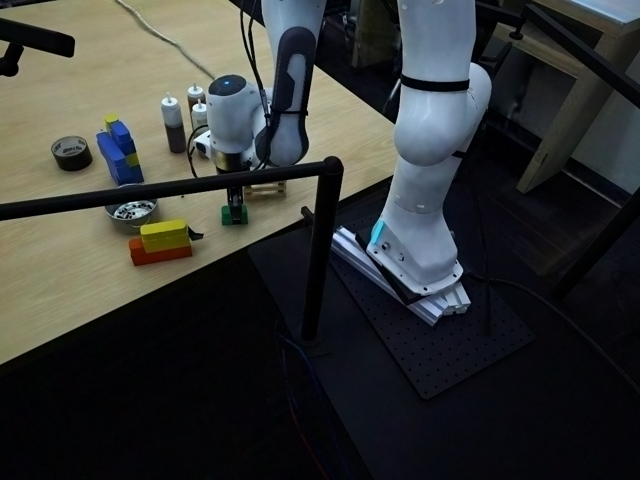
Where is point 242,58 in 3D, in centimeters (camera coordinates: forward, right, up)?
(162.5, -28.8, 67.2)

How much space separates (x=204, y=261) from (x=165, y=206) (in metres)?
0.21

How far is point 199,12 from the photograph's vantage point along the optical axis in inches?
72.47

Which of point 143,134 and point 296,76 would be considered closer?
point 296,76

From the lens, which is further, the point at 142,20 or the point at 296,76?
the point at 142,20

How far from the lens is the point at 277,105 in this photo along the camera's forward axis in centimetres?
75.6

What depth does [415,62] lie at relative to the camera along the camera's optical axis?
0.67m

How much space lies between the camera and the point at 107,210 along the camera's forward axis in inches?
40.62

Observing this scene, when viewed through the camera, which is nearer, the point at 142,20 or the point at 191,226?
the point at 191,226

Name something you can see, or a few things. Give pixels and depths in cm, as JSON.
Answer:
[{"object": "yellow toy block", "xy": [151, 233], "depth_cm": 92.1}, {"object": "sauce bottle", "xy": [175, 140], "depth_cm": 120.7}, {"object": "power strip cord", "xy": [197, 64], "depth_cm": 155.4}, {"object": "long blue toy block", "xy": [118, 165], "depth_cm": 104.3}]

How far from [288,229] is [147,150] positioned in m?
0.48

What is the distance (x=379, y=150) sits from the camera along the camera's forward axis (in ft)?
4.37

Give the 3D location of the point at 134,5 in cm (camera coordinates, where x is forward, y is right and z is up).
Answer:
(183.1, -77.3, 97.7)

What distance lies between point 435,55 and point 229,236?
2.057 feet

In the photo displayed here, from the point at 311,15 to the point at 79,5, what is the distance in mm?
1578

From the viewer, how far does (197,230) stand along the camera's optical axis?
106.3 cm

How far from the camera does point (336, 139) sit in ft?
4.43

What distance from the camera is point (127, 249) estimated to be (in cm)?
100.8
